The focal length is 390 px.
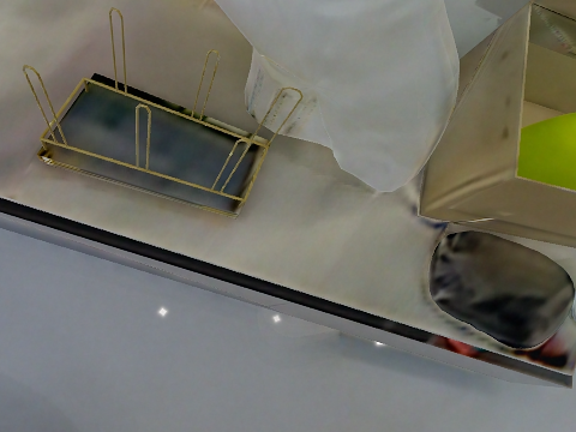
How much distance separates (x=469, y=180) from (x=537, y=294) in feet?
0.781

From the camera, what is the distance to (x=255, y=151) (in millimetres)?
484

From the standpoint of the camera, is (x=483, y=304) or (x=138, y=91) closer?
(x=138, y=91)

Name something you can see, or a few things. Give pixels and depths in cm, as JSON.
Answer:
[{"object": "dark tray", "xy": [167, 157], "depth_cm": 44.3}]

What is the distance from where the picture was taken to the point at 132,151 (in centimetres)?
43.1

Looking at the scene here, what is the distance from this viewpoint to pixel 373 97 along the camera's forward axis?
1.132 feet

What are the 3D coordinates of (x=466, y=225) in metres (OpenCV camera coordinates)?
(0.261, 0.013, 0.596)

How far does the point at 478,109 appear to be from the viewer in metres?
0.536

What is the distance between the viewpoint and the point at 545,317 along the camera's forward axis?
1.970 feet

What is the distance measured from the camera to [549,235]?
0.617 metres

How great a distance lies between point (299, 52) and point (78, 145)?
25.9 centimetres

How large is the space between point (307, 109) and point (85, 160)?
24.1 centimetres

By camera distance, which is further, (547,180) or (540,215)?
(547,180)

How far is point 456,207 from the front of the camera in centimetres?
52.7

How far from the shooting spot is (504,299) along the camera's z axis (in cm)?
58.0

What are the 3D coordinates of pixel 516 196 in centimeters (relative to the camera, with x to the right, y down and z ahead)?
(26.7, -2.3, 47.9)

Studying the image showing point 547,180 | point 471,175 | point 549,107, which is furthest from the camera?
point 549,107

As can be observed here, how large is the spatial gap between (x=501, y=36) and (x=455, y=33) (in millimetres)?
227
